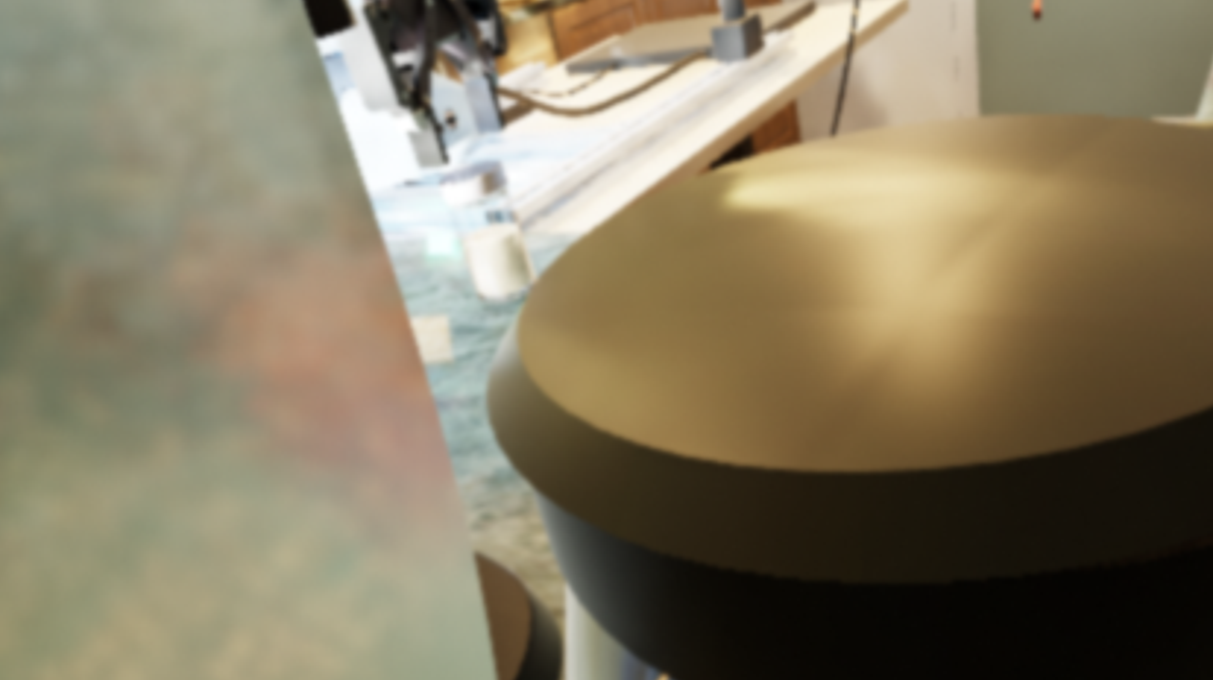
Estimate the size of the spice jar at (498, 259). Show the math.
Actual size ≈ 7.5 cm
Edge pixels: (478, 199), (512, 301)
Size in the image = √((512 - 478)² + (301 - 199)²) = 108 px
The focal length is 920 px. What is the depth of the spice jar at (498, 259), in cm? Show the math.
Depth = focal length × actual size / size in the image = 920 × 7.5 / 108 = 63.9 cm
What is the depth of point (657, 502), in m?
0.10
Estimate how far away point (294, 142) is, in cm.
20.9
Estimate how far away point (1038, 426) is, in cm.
8.8
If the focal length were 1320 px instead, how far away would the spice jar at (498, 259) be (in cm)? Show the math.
Depth = focal length × actual size / size in the image = 1320 × 7.5 / 108 = 91.7 cm
